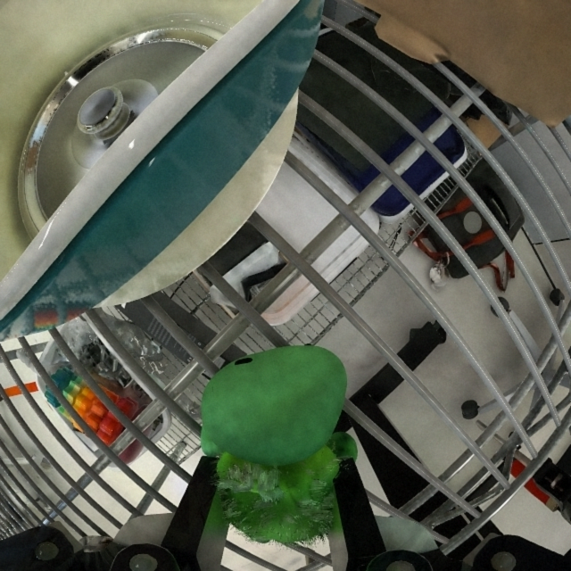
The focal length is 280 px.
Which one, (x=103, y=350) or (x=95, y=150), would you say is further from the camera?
(x=103, y=350)

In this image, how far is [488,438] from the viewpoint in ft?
0.268

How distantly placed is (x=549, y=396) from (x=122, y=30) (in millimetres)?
244

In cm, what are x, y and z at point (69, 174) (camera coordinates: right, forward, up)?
(-7.2, 7.0, 3.7)

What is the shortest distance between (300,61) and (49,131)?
10.9 centimetres

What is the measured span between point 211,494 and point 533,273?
1.216 m

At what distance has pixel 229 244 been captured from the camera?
42.4 cm

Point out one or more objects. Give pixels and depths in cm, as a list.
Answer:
- green plush toy (287, 388): 5.4 cm

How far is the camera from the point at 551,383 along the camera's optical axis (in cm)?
10.1

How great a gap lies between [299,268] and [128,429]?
0.261ft

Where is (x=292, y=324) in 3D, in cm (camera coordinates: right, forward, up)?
(1.9, 79.3, -11.0)

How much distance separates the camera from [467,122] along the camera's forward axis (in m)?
0.460

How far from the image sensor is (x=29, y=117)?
70 mm

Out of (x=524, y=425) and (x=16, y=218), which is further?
(x=524, y=425)

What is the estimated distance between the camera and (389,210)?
464 millimetres

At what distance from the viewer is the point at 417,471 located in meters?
0.079

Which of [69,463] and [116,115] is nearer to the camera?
[116,115]

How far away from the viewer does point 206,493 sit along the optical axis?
52 mm
